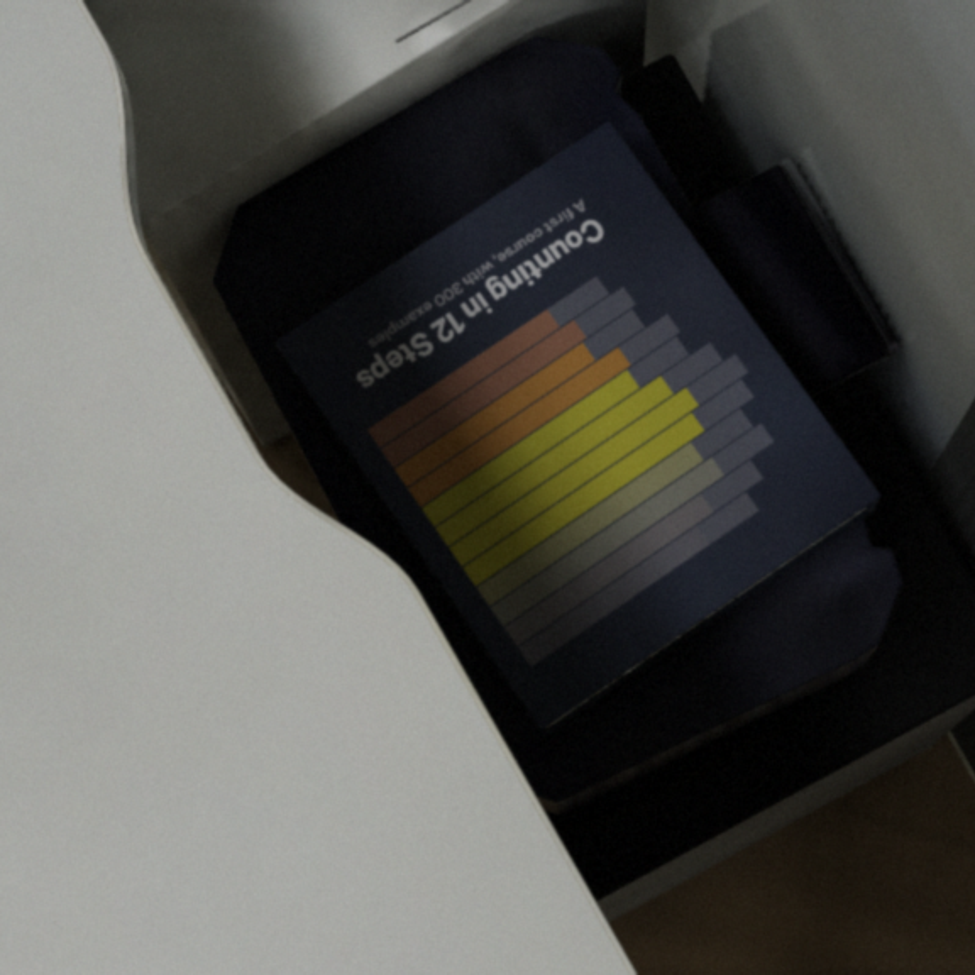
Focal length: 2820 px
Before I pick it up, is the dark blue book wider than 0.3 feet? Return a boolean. True
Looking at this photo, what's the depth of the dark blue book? About 4.6 feet
